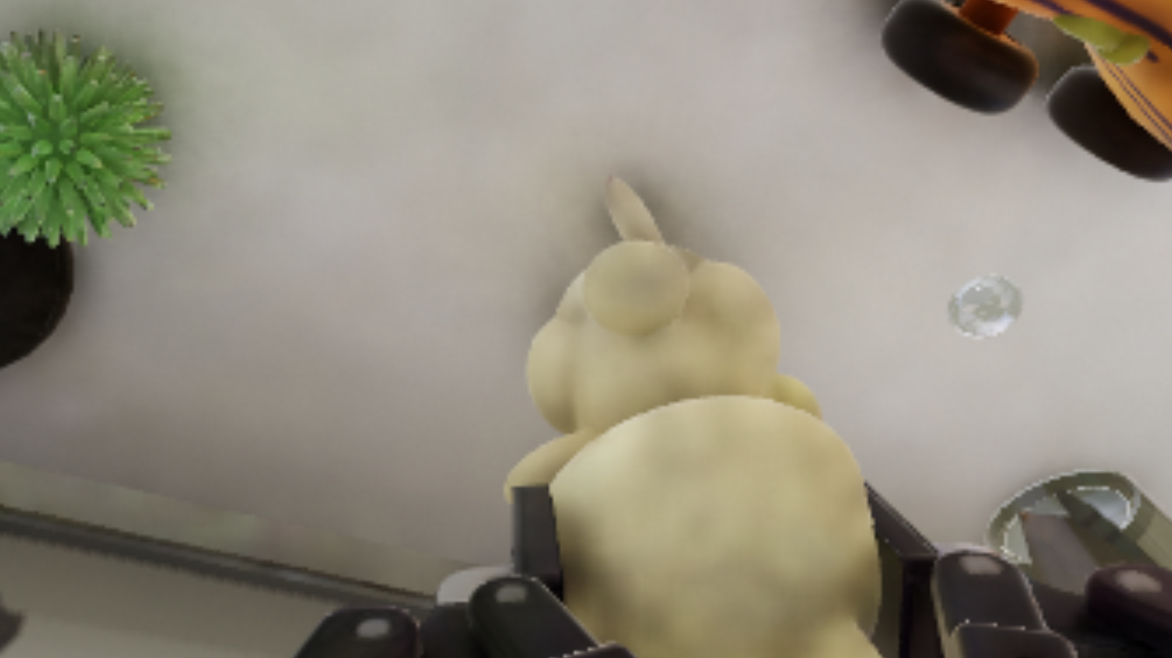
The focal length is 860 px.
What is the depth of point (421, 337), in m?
0.224
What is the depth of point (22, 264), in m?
0.194
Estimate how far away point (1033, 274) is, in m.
0.221
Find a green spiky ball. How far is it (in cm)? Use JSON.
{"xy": [57, 124], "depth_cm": 15.2}
